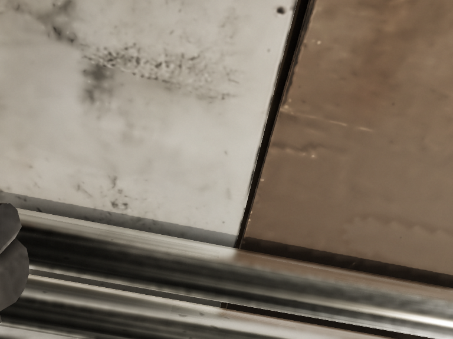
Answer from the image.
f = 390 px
> How should I move, left or right, to get my gripper in line with the silver pipe at (337, 301)?
Right, I think.
> Where do I need to move, side to side and up and down, to be pointing at pixel (80, 337)?
Move 14.8 cm to the left and 26.3 cm down.
> TCP to pixel (91, 262), side/vertical/depth components?
Should be 12.5 cm to the left, 17.2 cm down and 23.7 cm forward.
